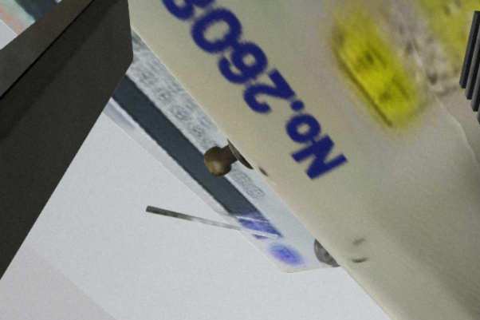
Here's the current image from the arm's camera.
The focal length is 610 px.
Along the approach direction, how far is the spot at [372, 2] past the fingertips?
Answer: 3.7 in
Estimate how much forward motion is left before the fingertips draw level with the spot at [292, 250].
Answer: 7.6 in
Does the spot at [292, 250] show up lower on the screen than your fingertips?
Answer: Yes
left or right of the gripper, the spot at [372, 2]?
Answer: Right
